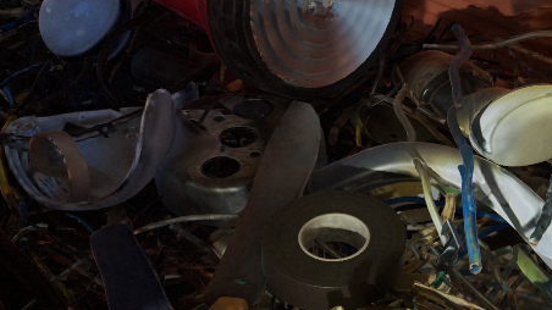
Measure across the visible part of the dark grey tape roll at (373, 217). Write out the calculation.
Physical span ~ 7.0 cm
Opposite edges: (261, 251), (405, 251)
Apparent span = 405 - 261 = 144 px
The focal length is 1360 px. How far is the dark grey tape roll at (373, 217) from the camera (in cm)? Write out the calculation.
Distance from the camera = focal length * physical span / apparent span = 1360 * 7.0 / 144 = 66.1 cm
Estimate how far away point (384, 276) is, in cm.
65.2
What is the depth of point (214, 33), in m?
0.793
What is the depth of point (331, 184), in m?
0.729
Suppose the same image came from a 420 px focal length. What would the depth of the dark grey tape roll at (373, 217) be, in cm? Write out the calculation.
Distance from the camera = focal length * physical span / apparent span = 420 * 7.0 / 144 = 20.4 cm
